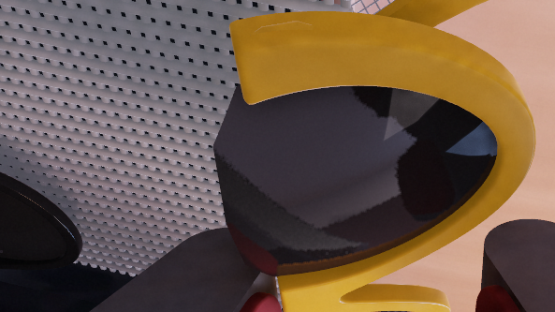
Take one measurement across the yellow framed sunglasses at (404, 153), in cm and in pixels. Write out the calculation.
Physical size: about 4.3 cm
Edges: (223, 208), (532, 115)
Size in pixels = sqrt((532 - 223)^2 + (208 - 115)^2) = 323 px
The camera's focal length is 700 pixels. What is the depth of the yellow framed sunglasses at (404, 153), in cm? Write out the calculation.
Distance from the camera = focal length * physical size / size in pixels = 700 * 4.3 / 323 = 9.3 cm
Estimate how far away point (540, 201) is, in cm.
204.5
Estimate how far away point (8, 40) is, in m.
0.193
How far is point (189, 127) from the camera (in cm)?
20.2
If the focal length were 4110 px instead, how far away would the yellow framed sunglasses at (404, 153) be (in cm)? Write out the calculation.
Distance from the camera = focal length * physical size / size in pixels = 4110 * 4.3 / 323 = 54.7 cm
